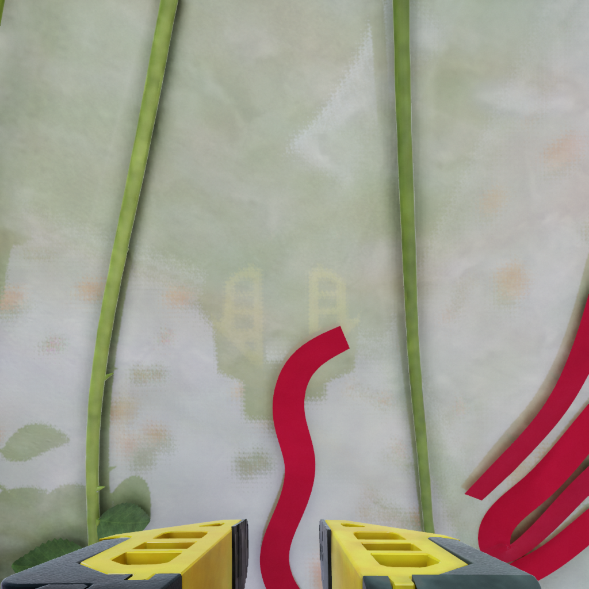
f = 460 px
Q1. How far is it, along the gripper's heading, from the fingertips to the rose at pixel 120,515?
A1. 4.8 centimeters

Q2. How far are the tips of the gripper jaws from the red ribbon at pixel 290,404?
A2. 5.0 centimeters

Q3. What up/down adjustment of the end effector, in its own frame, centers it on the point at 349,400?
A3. up 2.8 centimeters

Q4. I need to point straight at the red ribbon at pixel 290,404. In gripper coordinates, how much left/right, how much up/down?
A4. right 0.2 centimeters, up 2.7 centimeters

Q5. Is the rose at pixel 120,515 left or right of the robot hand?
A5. left

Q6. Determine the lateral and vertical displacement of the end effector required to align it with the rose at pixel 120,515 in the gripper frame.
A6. left 6.3 centimeters, down 1.8 centimeters

